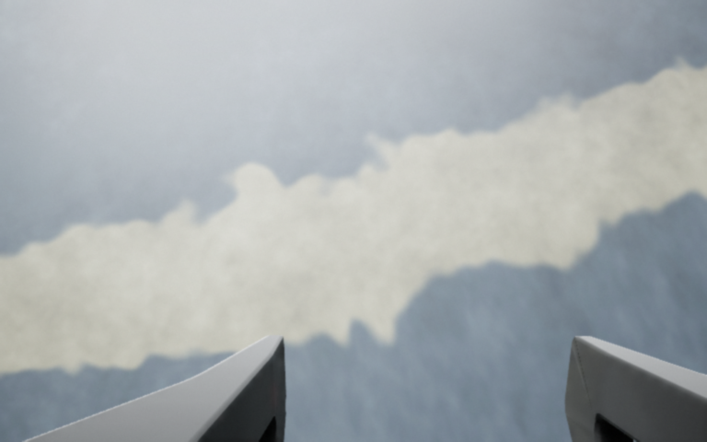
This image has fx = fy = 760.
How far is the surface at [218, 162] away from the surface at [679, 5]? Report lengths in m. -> 0.197 m
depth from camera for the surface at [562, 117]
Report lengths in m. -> 0.298 m
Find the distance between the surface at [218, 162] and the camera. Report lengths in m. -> 0.294 m
